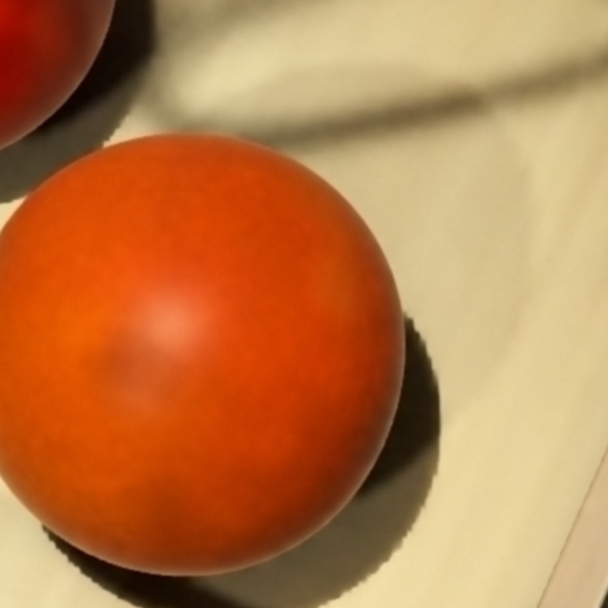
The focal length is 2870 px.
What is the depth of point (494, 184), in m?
0.518
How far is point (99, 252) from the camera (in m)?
0.442
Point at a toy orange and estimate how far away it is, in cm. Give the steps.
Location: (234, 427)
Opposite edges: (184, 133), (184, 575)
Size in pixels = 575 - 133 = 442 px
Physical size ≈ 7.0 cm
Distance from the camera = focal length * physical size / size in pixels = 2870 * 7.0 / 442 = 45.5 cm
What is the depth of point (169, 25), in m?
0.532
